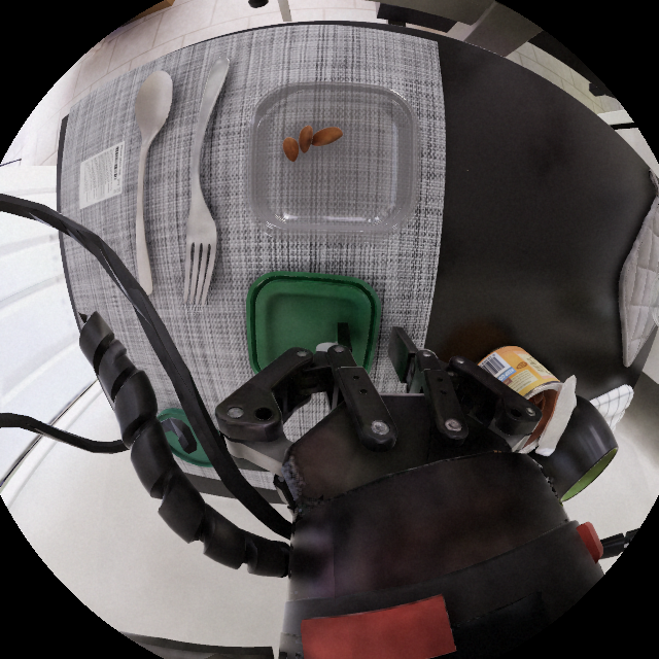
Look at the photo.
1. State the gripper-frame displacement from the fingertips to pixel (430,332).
Right 49 millimeters / up 0 millimeters / forward 8 millimeters.
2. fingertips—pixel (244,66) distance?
Around 214 millimeters.
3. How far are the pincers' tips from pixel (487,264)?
Around 105 millimeters.
